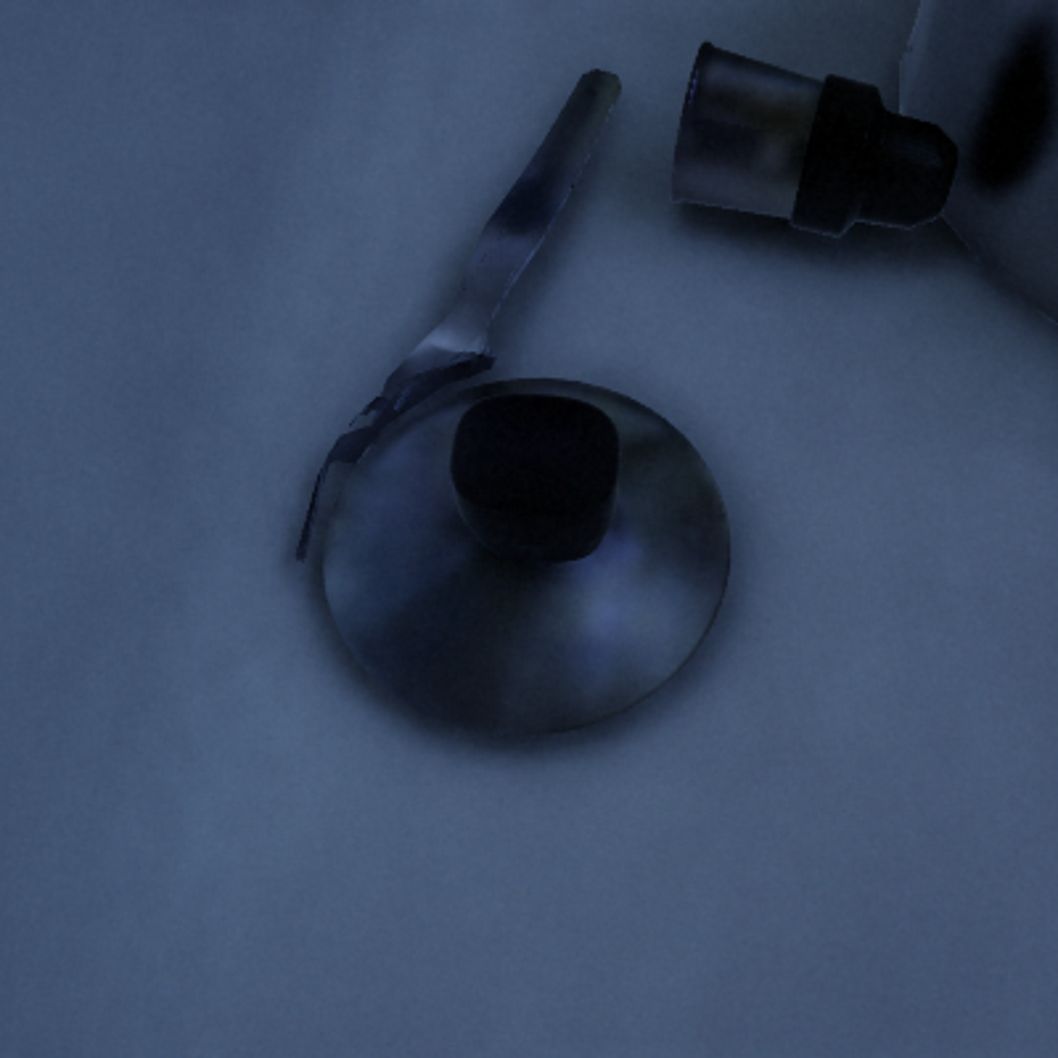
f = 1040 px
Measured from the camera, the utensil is 22.0 cm away.
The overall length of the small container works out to 6.2 cm.
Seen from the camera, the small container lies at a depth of 22.8 cm.
